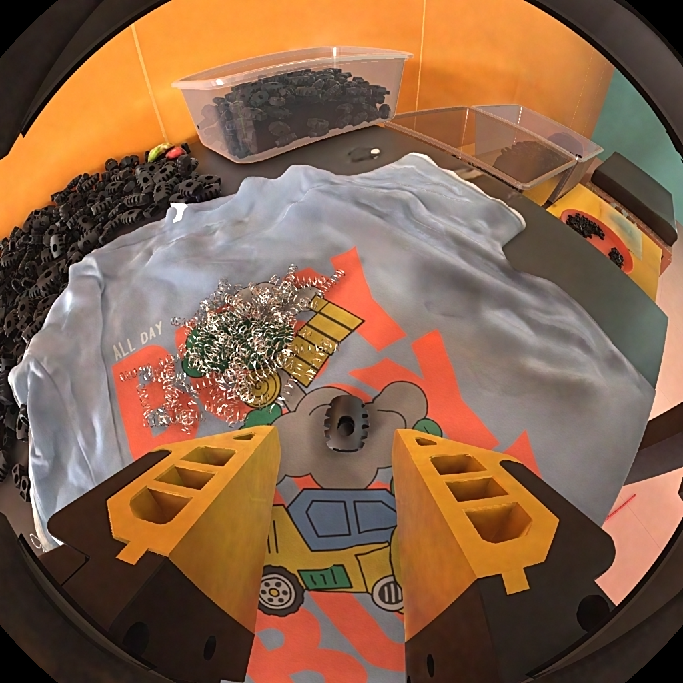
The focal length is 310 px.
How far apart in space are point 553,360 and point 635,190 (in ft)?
4.467

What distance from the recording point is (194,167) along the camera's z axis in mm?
226

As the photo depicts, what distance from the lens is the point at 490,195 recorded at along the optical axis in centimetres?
20.6

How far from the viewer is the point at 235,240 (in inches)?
6.84

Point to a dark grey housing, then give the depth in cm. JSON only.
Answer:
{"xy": [339, 412], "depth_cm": 10.9}

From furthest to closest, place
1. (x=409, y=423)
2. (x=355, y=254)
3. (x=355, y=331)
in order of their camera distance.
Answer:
(x=355, y=254)
(x=355, y=331)
(x=409, y=423)

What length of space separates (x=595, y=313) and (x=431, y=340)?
12.0 centimetres

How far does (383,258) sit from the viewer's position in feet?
0.517

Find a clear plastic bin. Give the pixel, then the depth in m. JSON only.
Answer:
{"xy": [231, 106], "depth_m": 0.179}

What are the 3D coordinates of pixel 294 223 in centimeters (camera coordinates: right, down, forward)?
(-2.8, -7.0, 17.0)

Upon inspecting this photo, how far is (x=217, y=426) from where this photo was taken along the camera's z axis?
4.59 inches

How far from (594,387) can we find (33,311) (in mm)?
368

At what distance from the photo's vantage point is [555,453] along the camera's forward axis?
0.341ft

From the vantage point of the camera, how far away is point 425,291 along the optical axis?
0.149 m

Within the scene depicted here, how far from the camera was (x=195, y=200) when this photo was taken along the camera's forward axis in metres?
0.212

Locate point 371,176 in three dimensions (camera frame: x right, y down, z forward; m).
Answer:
(0.022, -0.124, 0.207)

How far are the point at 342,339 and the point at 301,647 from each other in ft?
0.429

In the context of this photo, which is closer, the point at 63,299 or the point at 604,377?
the point at 604,377

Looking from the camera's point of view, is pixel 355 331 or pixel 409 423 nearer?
pixel 409 423
